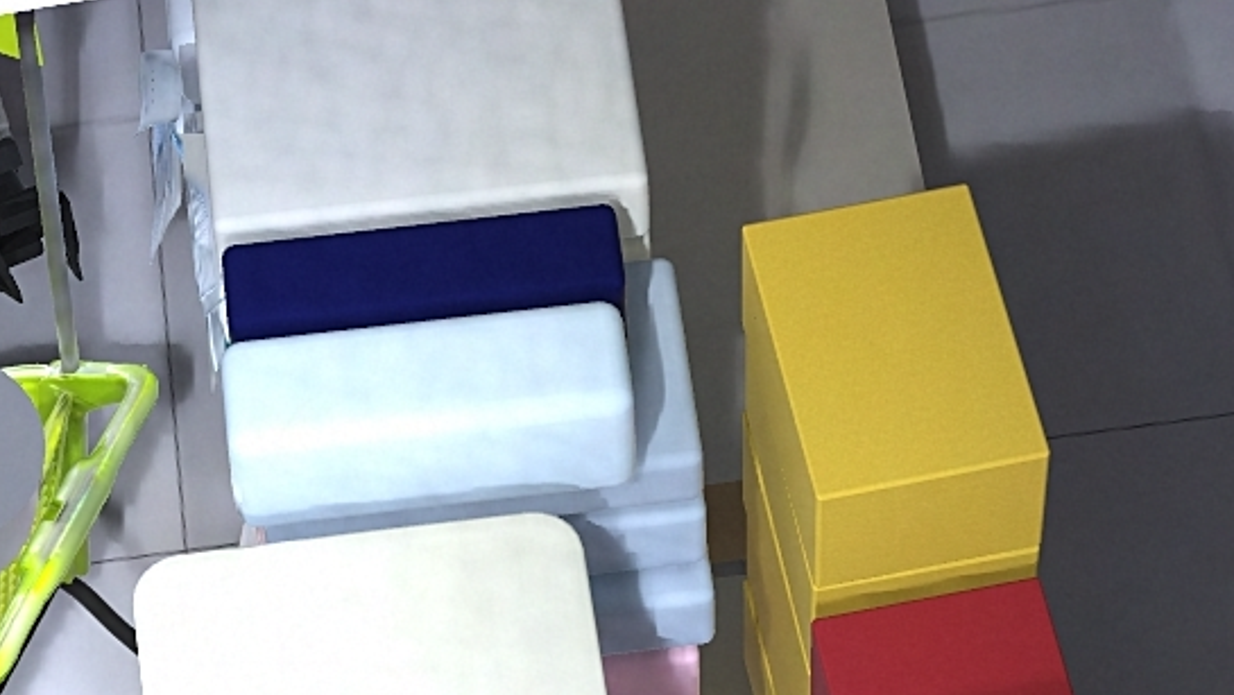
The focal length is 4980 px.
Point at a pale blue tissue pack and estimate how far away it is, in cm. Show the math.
Position in the image: (363, 388)
Endpoints: (226, 437), (633, 391)
Size in pixels = sqrt((633 - 226)^2 + (437 - 391)^2) = 410 px
Physical size ≈ 35.9 cm
Distance = focal length * physical size / size in pixels = 4980 * 35.9 / 410 = 436.1 cm
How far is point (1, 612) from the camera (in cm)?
493.0
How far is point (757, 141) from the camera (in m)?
5.605
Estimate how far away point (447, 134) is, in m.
4.568
